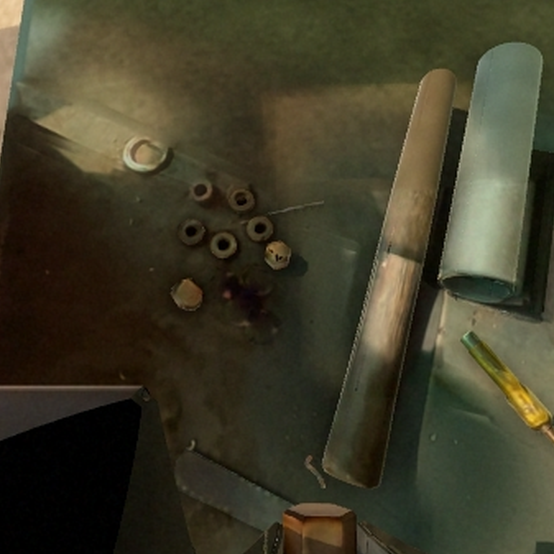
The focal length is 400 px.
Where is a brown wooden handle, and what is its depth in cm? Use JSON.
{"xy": [370, 364], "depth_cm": 24.7}
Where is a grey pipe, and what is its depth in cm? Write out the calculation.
Pixel: (493, 125)
Edges: (474, 297), (506, 43)
Span in pixels = sqrt((506 - 474)^2 + (297 - 43)^2) = 256 px
Physical span ≈ 19.4 cm
Depth = focal length * physical span / span in pixels = 400 * 19.4 / 256 = 30.3 cm
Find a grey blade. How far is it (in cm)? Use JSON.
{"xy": [211, 474], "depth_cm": 26.0}
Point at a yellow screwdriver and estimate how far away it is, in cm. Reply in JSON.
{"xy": [533, 418], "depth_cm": 25.5}
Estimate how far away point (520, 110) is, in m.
0.28
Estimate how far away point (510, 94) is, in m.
0.29
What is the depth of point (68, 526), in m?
0.02
